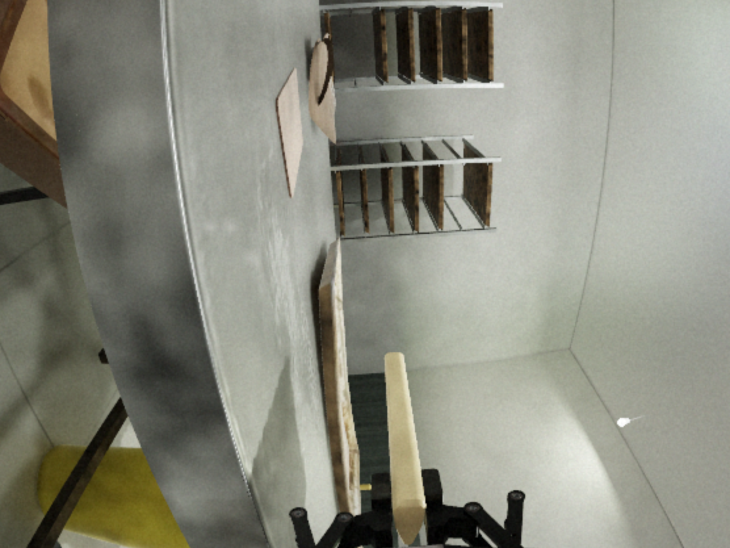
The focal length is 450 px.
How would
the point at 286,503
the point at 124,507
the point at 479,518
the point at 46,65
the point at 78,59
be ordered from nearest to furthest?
the point at 78,59, the point at 479,518, the point at 286,503, the point at 46,65, the point at 124,507

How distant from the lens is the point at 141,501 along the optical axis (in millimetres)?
848

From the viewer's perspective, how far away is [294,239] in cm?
37.8

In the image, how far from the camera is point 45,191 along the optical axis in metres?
0.435

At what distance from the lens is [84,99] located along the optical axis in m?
0.110

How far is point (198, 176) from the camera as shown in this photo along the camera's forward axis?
0.139 meters

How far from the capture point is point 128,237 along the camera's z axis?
0.415 ft

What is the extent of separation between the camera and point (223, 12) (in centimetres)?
16.4

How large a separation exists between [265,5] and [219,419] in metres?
0.262

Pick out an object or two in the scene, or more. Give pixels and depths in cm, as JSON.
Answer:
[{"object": "bench scraper", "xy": [411, 496], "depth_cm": 16.2}, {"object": "stained baking tray", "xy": [331, 295], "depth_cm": 47.3}, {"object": "pinkish-brown scraper", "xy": [285, 129], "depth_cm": 33.3}]

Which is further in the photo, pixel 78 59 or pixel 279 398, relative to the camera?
pixel 279 398

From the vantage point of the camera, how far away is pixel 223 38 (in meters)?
0.166

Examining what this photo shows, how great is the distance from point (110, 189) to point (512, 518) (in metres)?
0.178

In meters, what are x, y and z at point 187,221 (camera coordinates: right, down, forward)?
(-0.054, -0.015, 0.128)

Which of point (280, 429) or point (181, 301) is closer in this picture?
point (181, 301)

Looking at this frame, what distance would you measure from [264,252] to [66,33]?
0.160m

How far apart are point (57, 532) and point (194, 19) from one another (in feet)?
3.214

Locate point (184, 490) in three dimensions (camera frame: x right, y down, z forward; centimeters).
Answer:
(-7.7, 9.5, 16.8)
